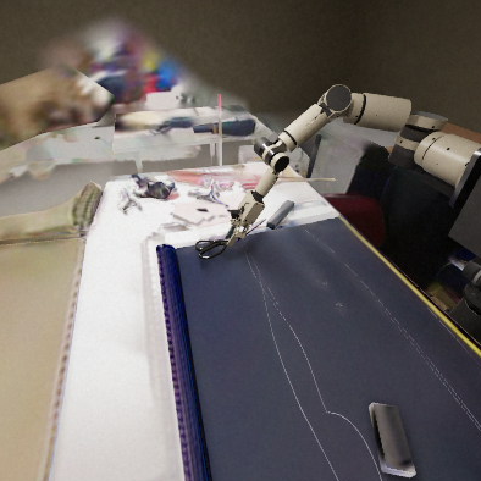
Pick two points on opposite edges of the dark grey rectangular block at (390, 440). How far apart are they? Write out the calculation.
Real size: about 6.0 cm
Opposite edges: (376, 444), (405, 436)
Size in pixels = sqrt((405 - 376)^2 + (444 - 436)^2) = 30 px
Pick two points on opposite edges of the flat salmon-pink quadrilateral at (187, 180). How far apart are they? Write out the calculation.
Real size: about 20.6 cm
Opposite edges: (172, 179), (211, 182)
Size in pixels = sqrt((211 - 172)^2 + (182 - 179)^2) = 39 px
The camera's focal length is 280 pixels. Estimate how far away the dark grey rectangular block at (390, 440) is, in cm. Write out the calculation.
Depth = focal length * real size / size in pixels = 280 * 6.0 / 30 = 56.0 cm
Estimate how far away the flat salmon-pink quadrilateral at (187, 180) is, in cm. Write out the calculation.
Depth = focal length * real size / size in pixels = 280 * 20.6 / 39 = 147.9 cm
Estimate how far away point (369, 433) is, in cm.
57.4
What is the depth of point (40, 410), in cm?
61.0
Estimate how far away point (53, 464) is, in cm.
54.6
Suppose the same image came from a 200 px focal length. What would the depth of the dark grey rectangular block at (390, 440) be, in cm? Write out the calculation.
Depth = focal length * real size / size in pixels = 200 * 6.0 / 30 = 40.0 cm
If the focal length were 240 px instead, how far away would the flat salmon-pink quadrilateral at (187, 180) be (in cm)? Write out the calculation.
Depth = focal length * real size / size in pixels = 240 * 20.6 / 39 = 126.8 cm
